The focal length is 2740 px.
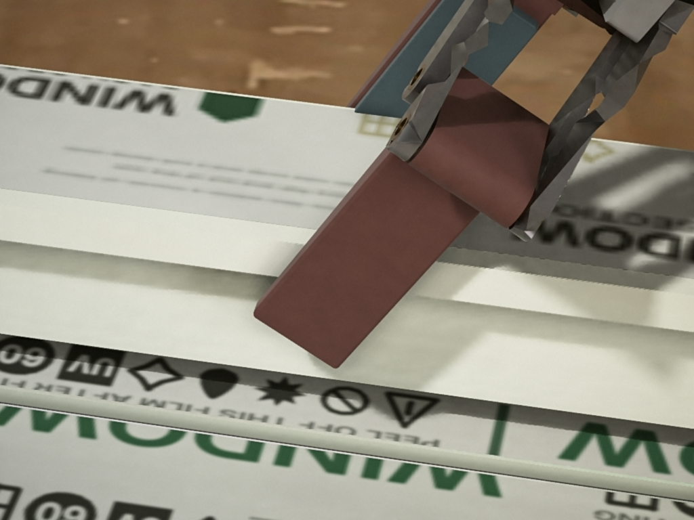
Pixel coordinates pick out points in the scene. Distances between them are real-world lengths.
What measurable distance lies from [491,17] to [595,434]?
0.124 meters

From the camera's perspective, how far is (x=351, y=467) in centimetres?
57.0

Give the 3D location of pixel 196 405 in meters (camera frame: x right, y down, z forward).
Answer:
(-0.032, 0.031, 0.586)

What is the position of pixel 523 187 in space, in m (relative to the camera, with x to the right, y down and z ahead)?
(0.032, -0.013, 0.500)

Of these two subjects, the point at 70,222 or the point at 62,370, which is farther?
the point at 62,370

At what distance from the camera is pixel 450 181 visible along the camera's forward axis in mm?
498

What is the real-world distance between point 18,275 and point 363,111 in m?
0.082

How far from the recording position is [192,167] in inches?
22.47

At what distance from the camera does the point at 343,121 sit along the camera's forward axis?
0.588 metres

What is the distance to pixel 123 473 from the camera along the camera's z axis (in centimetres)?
56.6

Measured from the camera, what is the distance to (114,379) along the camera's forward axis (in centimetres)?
59.2

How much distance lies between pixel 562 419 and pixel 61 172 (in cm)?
11.9

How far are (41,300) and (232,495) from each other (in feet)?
0.199

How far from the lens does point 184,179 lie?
0.567 meters

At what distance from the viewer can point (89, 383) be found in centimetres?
59.0

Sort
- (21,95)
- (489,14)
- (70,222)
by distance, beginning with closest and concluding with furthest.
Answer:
(489,14) → (70,222) → (21,95)

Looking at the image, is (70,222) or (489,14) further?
(70,222)

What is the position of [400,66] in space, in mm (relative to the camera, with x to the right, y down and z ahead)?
(11, -41, 583)

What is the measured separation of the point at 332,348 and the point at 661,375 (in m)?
0.068

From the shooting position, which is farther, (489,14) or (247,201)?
(247,201)

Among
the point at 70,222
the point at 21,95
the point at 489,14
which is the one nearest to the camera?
the point at 489,14

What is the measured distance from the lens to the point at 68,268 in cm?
57.5

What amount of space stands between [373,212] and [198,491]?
73mm
